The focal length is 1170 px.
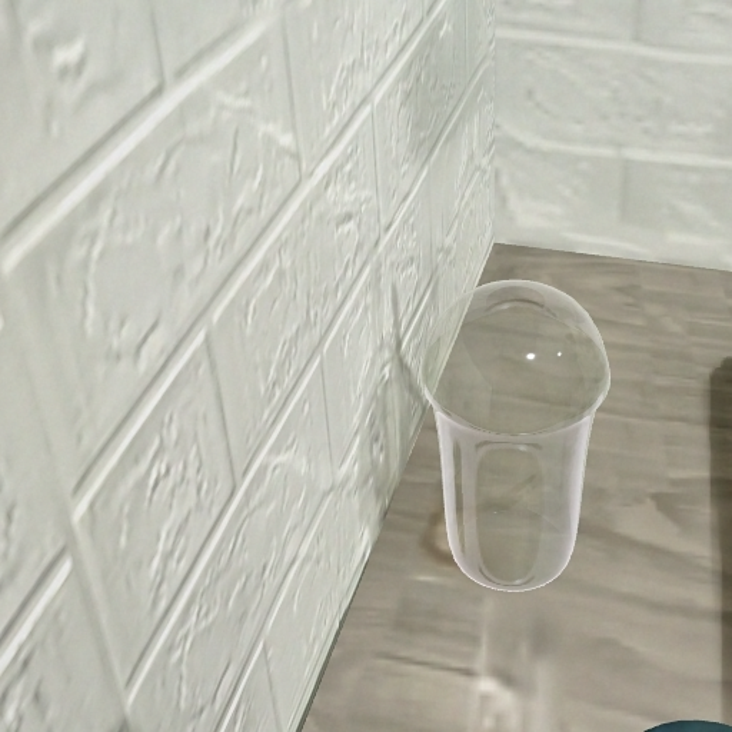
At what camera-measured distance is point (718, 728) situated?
1.425ft

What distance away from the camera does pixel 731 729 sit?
0.434 metres

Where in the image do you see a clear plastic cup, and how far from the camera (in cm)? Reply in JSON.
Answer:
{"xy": [503, 378], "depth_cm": 53.4}

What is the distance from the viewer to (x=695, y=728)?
1.427 feet
